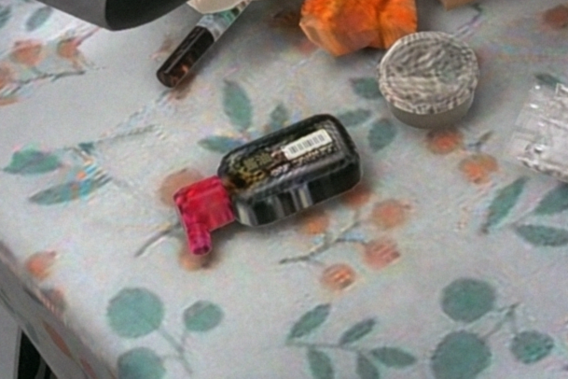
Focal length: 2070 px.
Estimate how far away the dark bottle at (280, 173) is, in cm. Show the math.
Actual span ~ 7.8 cm
Opposite edges: (228, 196), (354, 143)
Span in the image = sqrt((354 - 228)**2 + (196 - 143)**2) = 137 px
Depth = focal length * actual span / span in the image = 2070 * 7.8 / 137 = 117.9 cm
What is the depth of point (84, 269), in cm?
117.4
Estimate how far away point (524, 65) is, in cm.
124.0
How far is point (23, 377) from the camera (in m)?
1.96
